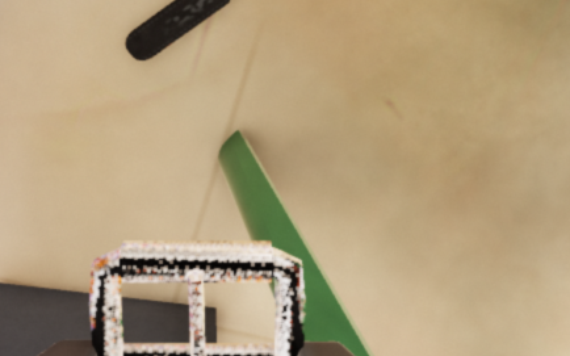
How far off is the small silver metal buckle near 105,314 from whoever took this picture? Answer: around 6.7 centimeters
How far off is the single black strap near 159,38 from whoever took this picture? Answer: around 42.7 centimeters
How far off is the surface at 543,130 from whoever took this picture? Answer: around 47.7 centimeters
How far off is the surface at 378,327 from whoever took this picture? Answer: around 52.9 centimeters
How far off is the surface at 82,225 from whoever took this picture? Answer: around 47.6 centimeters
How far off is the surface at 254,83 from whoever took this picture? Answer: around 44.7 centimeters
